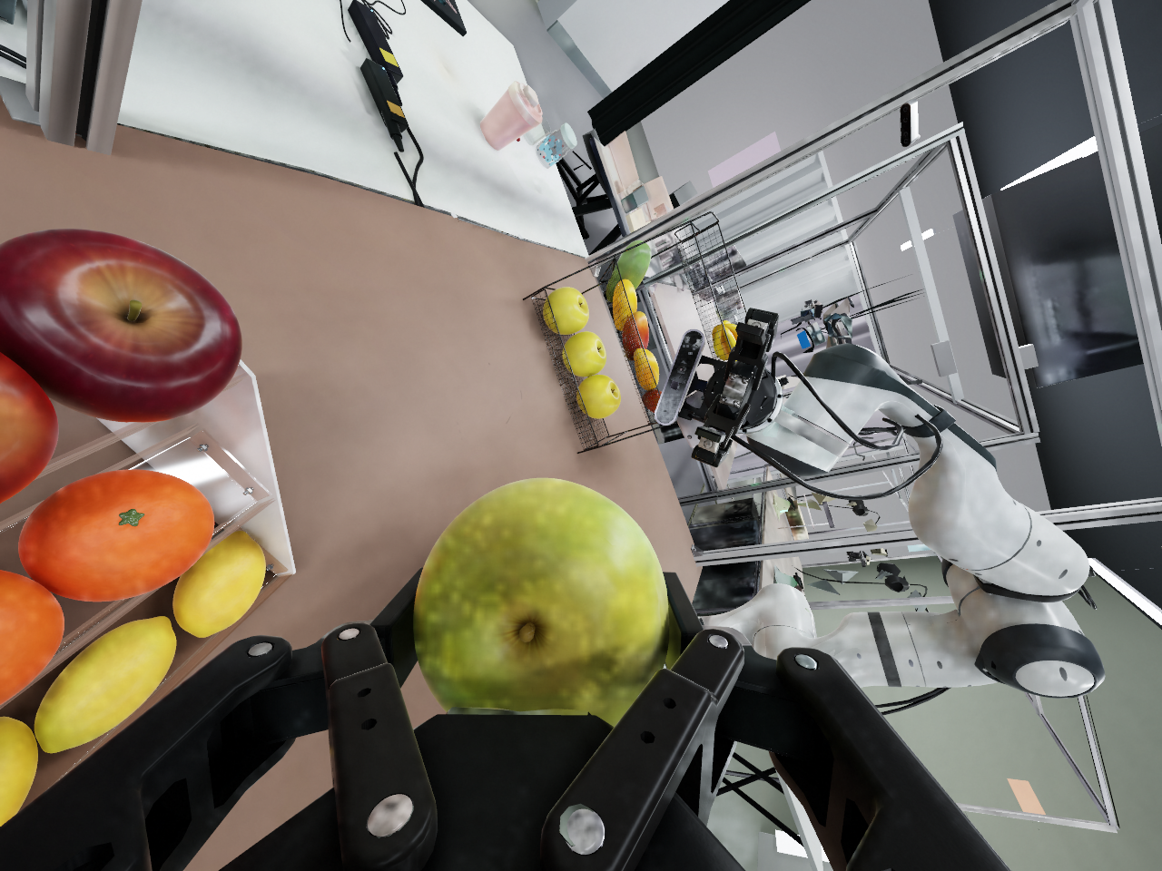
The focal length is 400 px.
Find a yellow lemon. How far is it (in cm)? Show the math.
Position in the image: (103, 680)
Edges: (79, 654), (131, 713)
Size in the image = sqrt((131 - 79)**2 + (713 - 654)**2) = 79 px
Actual size ~ 5.5 cm
Distance = focal length * actual size / size in the image = 400 * 5.5 / 79 = 27.8 cm
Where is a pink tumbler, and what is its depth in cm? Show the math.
Position in the image: (506, 121)
Edges: (487, 141), (536, 93)
Size in the image = sqrt((536 - 487)**2 + (141 - 93)**2) = 69 px
Actual size ~ 16.3 cm
Distance = focal length * actual size / size in the image = 400 * 16.3 / 69 = 94.5 cm
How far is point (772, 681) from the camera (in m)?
0.09
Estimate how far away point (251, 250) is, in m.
0.48
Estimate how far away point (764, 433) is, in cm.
54.0
